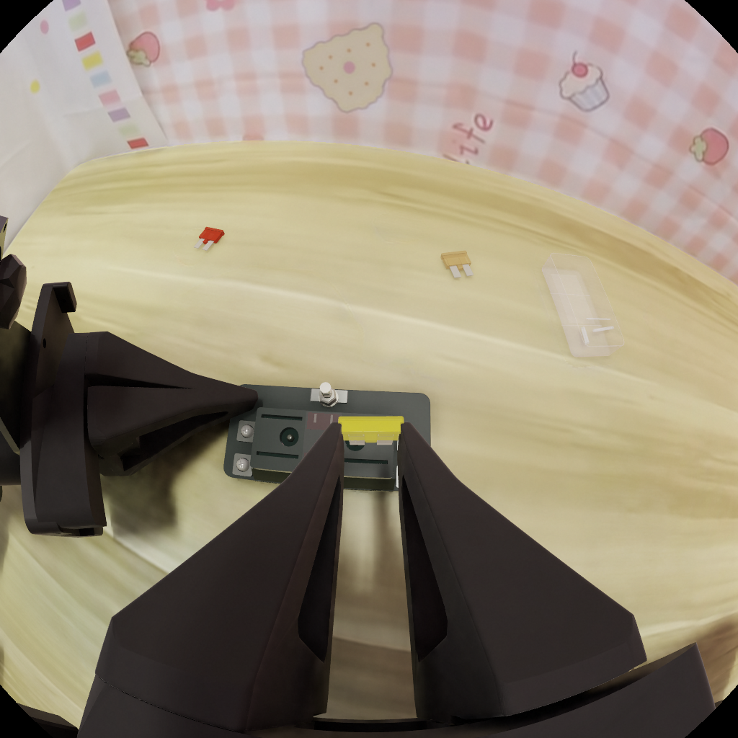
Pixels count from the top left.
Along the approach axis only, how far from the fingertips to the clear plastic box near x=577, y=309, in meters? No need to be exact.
approximately 0.11 meters

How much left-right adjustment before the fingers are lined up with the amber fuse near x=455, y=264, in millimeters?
right: 54 millimeters

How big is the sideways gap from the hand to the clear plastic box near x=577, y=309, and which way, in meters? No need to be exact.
right: 0.14 meters

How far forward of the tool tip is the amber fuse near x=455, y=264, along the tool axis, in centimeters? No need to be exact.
approximately 13 centimeters

